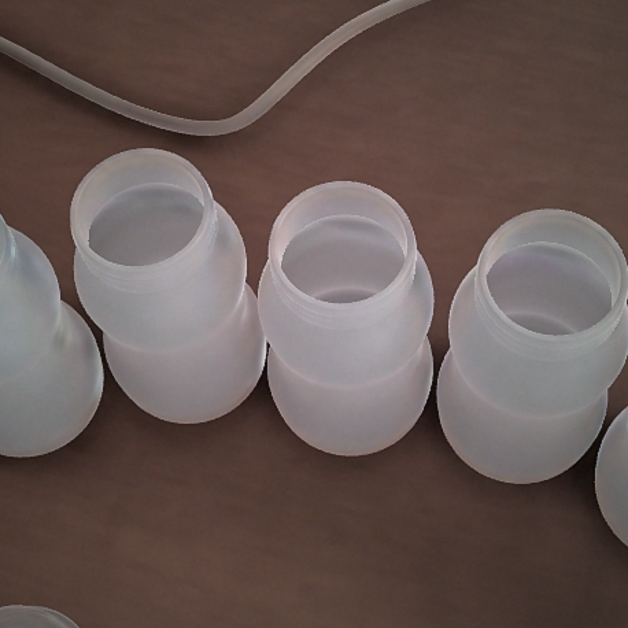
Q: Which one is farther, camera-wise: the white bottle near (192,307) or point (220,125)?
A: point (220,125)
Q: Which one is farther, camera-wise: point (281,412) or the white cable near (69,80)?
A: white cable near (69,80)
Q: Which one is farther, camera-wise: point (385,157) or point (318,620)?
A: point (385,157)
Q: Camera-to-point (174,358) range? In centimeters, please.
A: 37.5
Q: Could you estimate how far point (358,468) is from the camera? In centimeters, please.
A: 41.6
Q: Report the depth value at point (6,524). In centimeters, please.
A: 41.4
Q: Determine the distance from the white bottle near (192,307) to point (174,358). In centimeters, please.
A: 2.8
